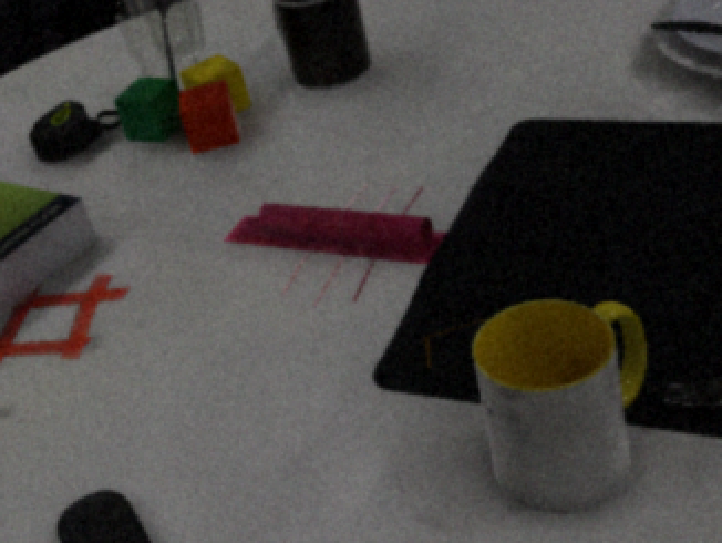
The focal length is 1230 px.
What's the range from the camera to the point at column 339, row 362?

Approx. 90.9 cm.

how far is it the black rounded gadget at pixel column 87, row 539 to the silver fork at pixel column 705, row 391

Approx. 40.3 cm.

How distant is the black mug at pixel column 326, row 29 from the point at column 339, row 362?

Approx. 44.5 cm.

